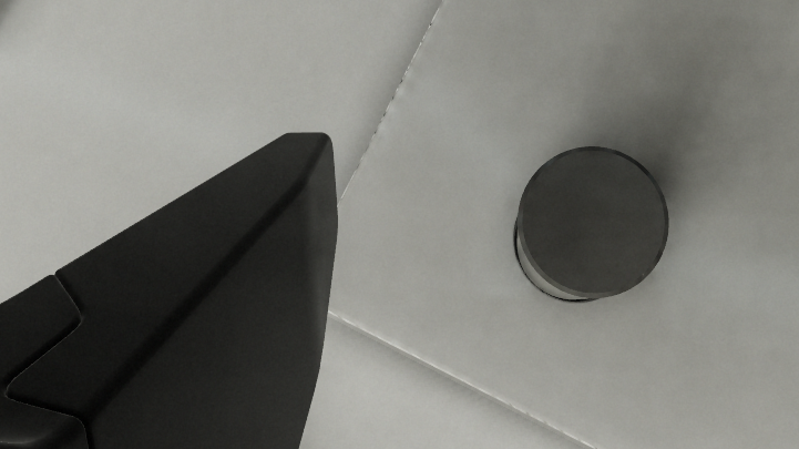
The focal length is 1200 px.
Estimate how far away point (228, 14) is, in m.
0.184
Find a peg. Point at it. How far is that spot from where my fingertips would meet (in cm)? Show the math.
Where the fingertips would meet: pixel (606, 186), depth ≈ 11.0 cm
Peg: pixel (565, 244), depth ≈ 12.7 cm
Forward = object depth − fingertip depth = 12.7 − 11.0 = 1.7 cm
Right of the fingertips ≈ -0.3 cm
Down from the fingertips ≈ 0.8 cm
Straight-line distance = √(forward² + right² + down²) = √(1.7² + (-0.3)² + 0.8²) = 1.9 cm
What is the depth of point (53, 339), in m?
0.067
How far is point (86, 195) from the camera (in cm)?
17.9
